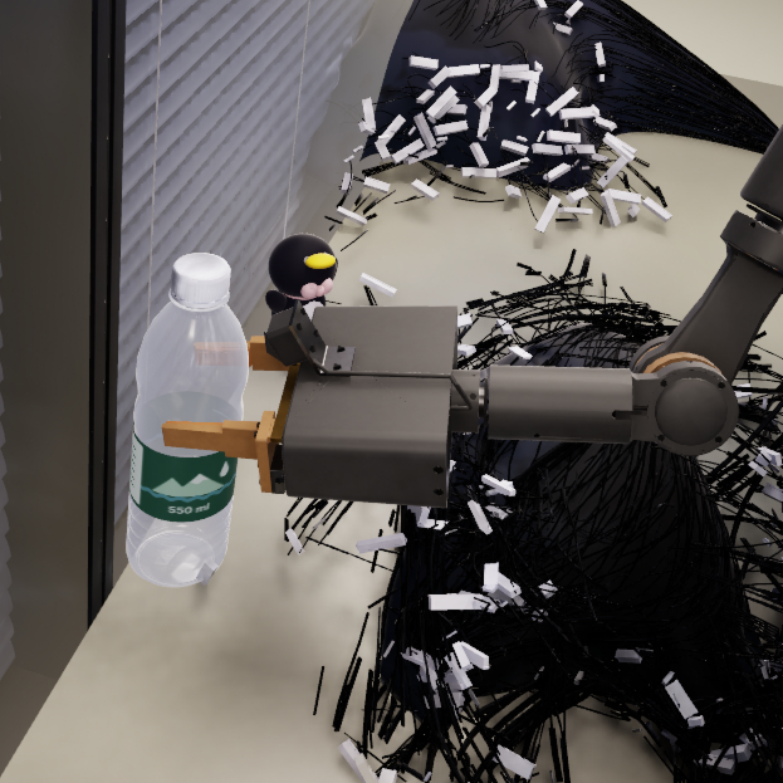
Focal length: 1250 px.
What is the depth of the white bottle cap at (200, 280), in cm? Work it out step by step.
Physical size ≈ 3.2 cm
Edge pixels: (171, 280), (229, 280)
Size in the image = 229 - 171 = 58 px
Depth = focal length * physical size / size in the image = 1250 * 3.2 / 58 = 69.0 cm
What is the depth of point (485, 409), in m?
0.700
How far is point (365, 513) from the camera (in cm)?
87.3
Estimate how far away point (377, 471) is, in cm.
66.2
